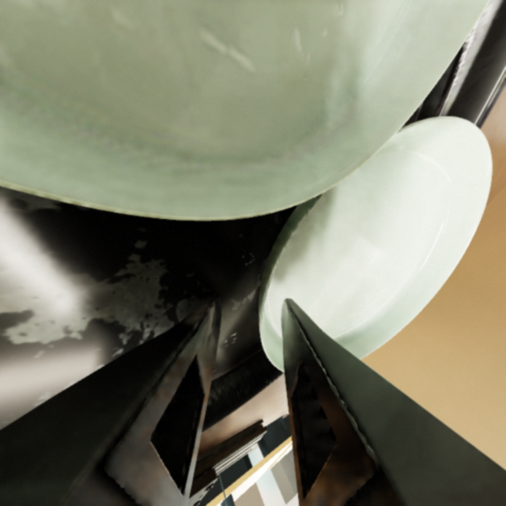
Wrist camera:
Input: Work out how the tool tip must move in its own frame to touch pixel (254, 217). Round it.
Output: 0 inches right, 2 inches up and 0 inches forward.
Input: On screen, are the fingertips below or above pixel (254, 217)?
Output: Below.
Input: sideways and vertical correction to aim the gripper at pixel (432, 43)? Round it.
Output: 3 inches right and 4 inches up.
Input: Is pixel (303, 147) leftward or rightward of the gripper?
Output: Right.
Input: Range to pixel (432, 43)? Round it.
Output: 3 inches.
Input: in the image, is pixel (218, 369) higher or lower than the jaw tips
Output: Lower.
